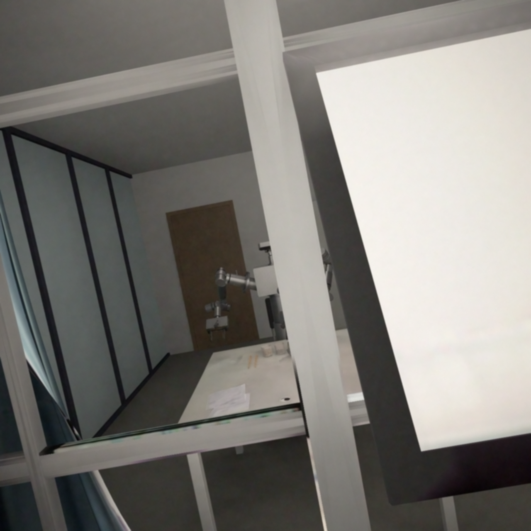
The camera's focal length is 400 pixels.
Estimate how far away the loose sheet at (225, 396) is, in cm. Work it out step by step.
True size ≈ 19.7 cm
Endpoints: (207, 401), (245, 391)
Size in the image = √((245 − 207)² + (401 − 391)²) = 39 px
Distance = focal length × true size / size in the image = 400 × 19.7 / 39 = 202.1 cm
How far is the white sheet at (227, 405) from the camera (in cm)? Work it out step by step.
True size ≈ 17.9 cm
Endpoints: (212, 409), (249, 401)
Size in the image = √((249 − 212)² + (409 − 401)²) = 38 px
Distance = focal length × true size / size in the image = 400 × 17.9 / 38 = 188.4 cm
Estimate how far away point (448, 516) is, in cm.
179.6
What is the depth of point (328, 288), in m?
2.838
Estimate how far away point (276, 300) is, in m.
3.017
